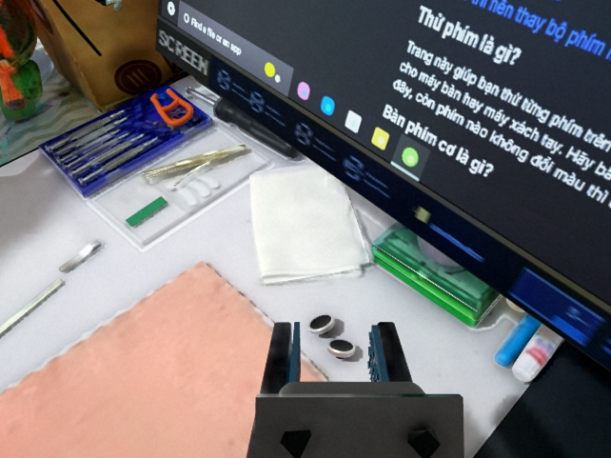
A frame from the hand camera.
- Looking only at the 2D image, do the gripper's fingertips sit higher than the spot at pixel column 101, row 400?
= yep
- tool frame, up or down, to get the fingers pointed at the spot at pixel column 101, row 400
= down
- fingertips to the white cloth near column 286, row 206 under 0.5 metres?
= yep
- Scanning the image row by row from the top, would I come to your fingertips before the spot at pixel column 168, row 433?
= yep
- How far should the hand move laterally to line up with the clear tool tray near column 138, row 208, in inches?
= left by 6
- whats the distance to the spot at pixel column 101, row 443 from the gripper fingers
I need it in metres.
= 0.16
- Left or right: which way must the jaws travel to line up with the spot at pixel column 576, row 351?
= right
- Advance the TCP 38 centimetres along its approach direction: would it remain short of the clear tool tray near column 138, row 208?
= nope
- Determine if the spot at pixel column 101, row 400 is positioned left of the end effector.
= yep
